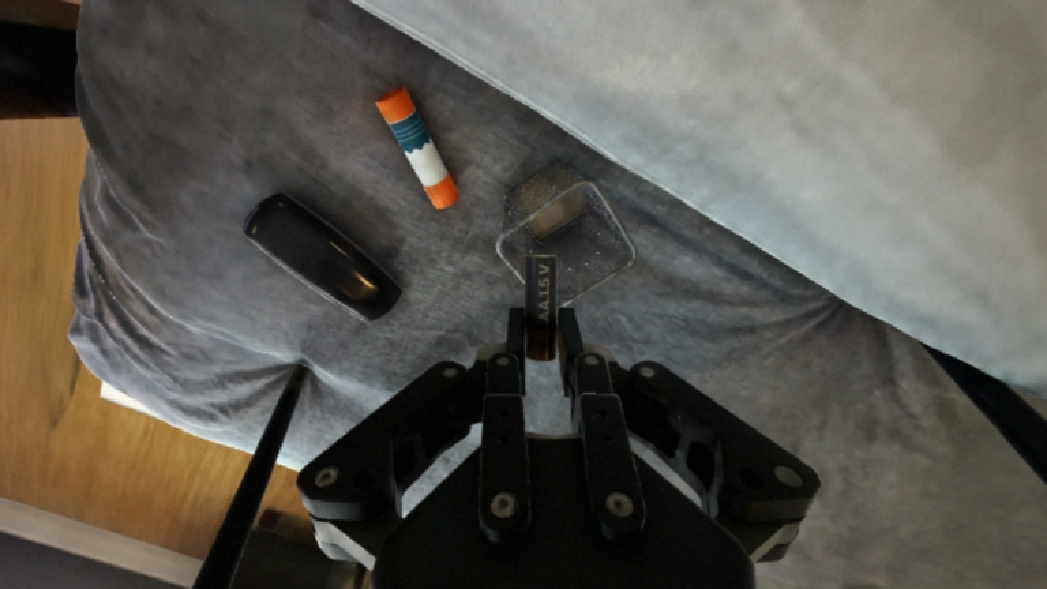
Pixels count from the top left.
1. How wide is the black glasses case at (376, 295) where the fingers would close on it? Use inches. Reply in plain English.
The black glasses case at (376, 295) is roughly 2.4 in across.
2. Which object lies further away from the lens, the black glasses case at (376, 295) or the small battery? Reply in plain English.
Between the black glasses case at (376, 295) and the small battery, the object deeper in the scene is the black glasses case.
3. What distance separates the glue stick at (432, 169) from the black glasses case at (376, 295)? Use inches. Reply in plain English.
From the glue stick at (432, 169) to the black glasses case at (376, 295) it is 5.9 in.
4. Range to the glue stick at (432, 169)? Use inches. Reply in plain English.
The glue stick at (432, 169) has a depth from the camera of 13.9 in.
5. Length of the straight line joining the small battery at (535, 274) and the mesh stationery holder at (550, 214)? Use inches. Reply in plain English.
As the crow flies, the small battery at (535, 274) to the mesh stationery holder at (550, 214) is 10.4 in.
